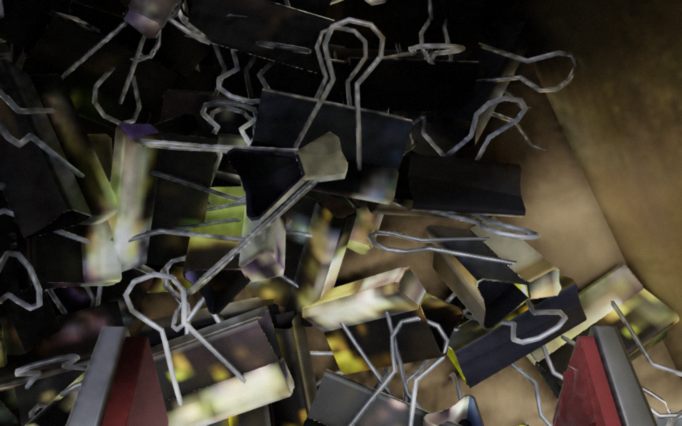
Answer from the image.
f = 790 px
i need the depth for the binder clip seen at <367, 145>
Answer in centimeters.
About 21.6 cm.
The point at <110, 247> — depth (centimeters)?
Depth: 21.4 cm.
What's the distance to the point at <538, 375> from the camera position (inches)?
Approximately 9.8 in.
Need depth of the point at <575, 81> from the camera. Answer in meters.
0.243 m, roughly.
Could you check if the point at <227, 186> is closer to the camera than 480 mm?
Yes.
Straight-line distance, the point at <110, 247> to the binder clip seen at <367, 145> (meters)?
About 0.075 m apart.
